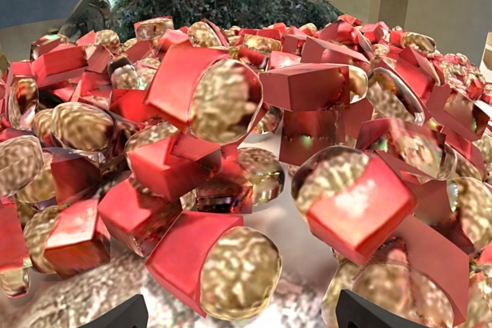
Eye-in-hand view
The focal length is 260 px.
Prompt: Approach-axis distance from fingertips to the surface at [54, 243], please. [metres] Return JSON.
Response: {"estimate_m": 0.066}

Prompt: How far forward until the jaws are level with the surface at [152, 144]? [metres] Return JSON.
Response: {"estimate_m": 0.133}

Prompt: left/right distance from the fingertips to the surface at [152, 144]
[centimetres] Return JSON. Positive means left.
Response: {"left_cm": 7.5}

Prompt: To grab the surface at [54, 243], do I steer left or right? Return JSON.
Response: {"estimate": "left"}

